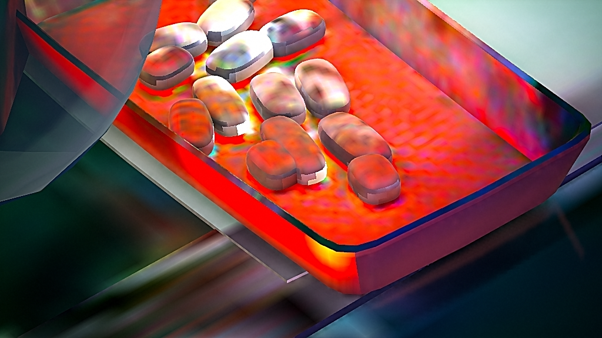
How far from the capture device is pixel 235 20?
0.547 metres

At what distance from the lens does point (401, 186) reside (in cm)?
50.0

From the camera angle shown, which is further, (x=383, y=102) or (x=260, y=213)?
(x=383, y=102)

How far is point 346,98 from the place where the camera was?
1.706ft

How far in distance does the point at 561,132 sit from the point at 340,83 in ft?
0.196

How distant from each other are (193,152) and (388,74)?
0.070m

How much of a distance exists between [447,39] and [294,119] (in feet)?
0.144

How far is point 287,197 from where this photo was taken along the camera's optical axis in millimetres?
498

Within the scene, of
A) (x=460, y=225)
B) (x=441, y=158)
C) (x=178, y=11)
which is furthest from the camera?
(x=178, y=11)

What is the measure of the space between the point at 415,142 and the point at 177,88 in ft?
0.212

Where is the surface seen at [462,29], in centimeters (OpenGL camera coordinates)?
(4.0, 3.5, -52.0)

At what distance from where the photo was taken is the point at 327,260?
1.523 ft

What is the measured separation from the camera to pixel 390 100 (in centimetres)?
52.6

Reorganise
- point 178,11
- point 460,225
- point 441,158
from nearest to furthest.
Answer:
point 460,225, point 441,158, point 178,11

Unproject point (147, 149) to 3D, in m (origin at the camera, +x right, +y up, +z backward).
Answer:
(-0.038, 0.005, -0.514)

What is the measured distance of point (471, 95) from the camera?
1.704 feet

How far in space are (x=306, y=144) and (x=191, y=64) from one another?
48 millimetres

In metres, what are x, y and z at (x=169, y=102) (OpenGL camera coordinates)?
(-0.033, 0.017, -0.529)

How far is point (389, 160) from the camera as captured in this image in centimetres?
50.2

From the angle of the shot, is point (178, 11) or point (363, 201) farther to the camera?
point (178, 11)

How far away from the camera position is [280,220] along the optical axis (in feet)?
1.540

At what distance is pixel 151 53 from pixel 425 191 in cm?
8.5
